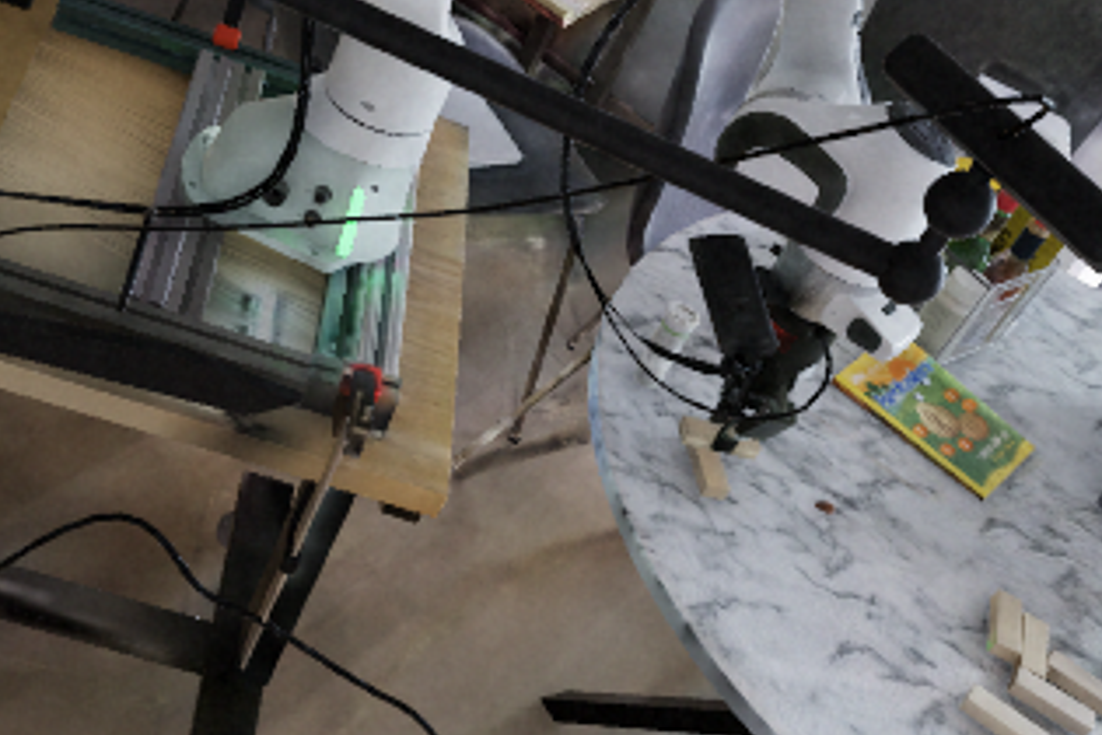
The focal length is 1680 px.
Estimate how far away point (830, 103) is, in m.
1.345
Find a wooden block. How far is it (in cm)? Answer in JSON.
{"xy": [1023, 680], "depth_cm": 147.8}
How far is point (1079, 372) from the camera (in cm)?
191.9
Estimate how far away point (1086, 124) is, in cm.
279.5
